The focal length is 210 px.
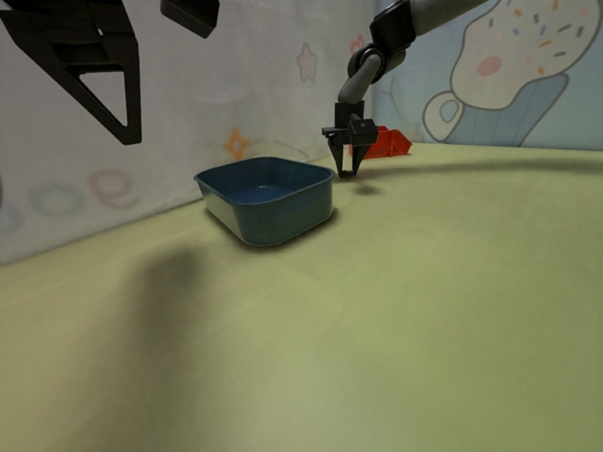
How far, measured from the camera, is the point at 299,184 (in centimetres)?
39.9

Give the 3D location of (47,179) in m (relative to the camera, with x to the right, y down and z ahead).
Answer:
(-0.369, -0.067, 0.309)

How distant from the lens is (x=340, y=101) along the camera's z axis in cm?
41.1

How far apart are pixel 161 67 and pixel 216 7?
0.713ft

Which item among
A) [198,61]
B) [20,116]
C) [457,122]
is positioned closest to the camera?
[20,116]

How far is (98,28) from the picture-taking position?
19.9cm

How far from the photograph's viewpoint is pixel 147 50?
32.0cm

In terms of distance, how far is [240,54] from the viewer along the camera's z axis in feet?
1.334

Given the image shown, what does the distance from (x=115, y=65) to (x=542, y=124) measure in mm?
805

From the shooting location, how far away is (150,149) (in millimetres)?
368

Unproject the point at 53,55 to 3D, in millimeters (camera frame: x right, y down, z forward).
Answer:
(-167, -115, 143)

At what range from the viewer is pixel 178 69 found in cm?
35.2

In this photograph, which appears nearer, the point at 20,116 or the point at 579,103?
the point at 20,116

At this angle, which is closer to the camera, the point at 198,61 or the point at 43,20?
the point at 43,20

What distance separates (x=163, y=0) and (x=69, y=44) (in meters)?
0.081

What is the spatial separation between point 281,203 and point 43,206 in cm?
36.6

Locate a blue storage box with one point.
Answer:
(296, 195)

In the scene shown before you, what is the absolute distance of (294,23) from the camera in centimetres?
46.6
